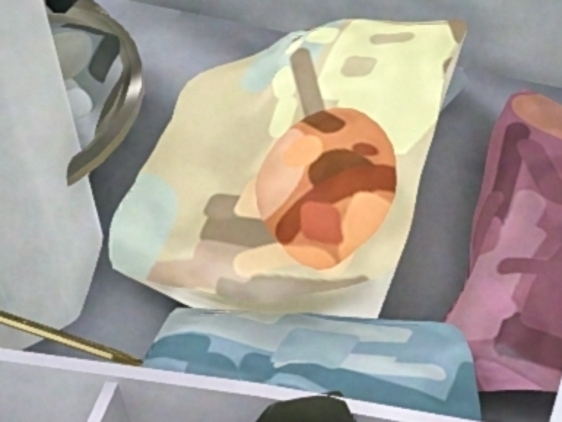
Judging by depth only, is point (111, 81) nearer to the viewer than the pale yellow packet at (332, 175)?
No
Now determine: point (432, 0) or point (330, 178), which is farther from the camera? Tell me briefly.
Looks like point (432, 0).
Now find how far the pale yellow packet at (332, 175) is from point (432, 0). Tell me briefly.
2.0 inches or so.
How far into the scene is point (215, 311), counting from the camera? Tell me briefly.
Point (215, 311) sits about 8.4 inches away.
